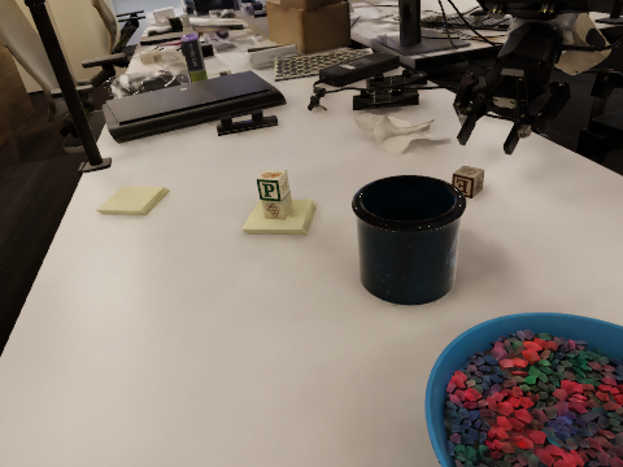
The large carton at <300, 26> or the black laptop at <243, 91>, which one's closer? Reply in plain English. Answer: Closer: the black laptop
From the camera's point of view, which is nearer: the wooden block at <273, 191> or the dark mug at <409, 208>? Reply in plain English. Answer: The dark mug, by the look of it.
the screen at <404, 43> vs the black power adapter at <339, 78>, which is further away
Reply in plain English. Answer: The screen is deeper.
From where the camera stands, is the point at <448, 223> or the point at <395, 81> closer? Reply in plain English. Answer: The point at <448, 223> sits closer.
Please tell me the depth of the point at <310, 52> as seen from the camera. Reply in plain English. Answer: Approximately 151.0 cm.
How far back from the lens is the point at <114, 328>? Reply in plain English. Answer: Roughly 46.9 cm.
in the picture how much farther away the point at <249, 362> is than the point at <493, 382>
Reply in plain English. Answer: Looks like 10.3 cm.
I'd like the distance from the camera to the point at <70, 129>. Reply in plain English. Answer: Its depth is about 180.0 cm.
